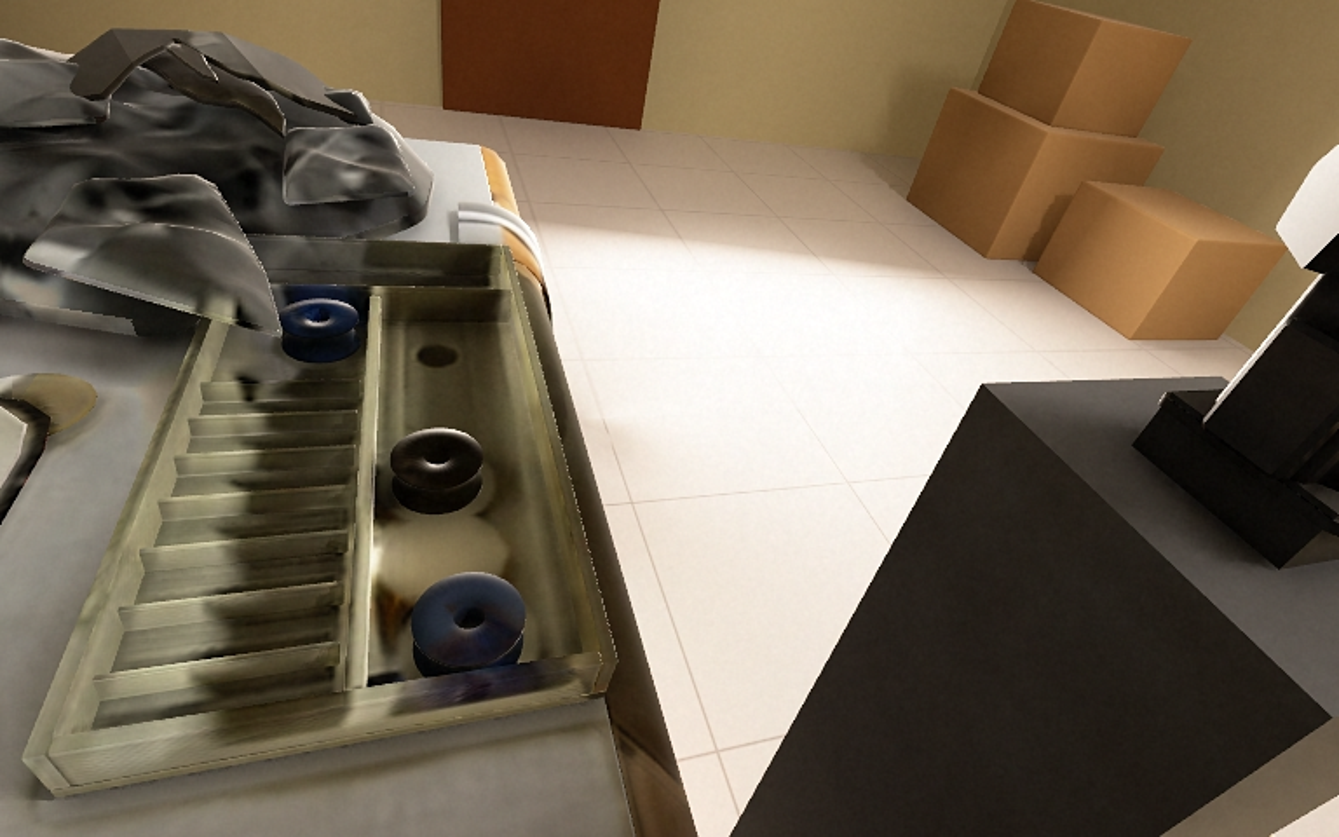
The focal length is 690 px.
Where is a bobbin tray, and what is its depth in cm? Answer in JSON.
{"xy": [290, 644], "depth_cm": 12.9}
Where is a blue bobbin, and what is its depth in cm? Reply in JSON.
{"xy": [326, 337], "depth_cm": 19.2}
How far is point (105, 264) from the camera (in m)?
0.162
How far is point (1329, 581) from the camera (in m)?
0.211
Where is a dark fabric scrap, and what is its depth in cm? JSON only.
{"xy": [126, 44], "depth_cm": 25.8}
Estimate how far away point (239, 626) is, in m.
0.130
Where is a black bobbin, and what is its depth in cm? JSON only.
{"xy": [450, 469], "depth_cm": 16.0}
